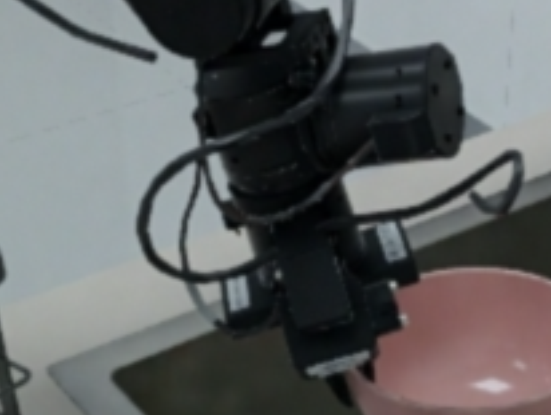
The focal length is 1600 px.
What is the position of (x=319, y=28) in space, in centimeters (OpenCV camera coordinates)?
(2.2, -8.7, 78.4)

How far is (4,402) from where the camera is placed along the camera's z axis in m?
0.676

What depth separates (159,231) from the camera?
8.264 ft

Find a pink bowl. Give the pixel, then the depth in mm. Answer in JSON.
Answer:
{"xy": [493, 365], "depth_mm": 961}

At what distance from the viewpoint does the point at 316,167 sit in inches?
31.30

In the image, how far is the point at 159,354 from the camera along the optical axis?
93.0 centimetres

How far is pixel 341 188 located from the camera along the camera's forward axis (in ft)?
2.706

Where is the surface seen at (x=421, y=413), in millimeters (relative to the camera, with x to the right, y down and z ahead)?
(76, 109, 838)

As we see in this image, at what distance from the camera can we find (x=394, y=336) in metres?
0.952

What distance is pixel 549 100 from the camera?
239.7 centimetres

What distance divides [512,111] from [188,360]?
161.5cm

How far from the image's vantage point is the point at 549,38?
2354mm
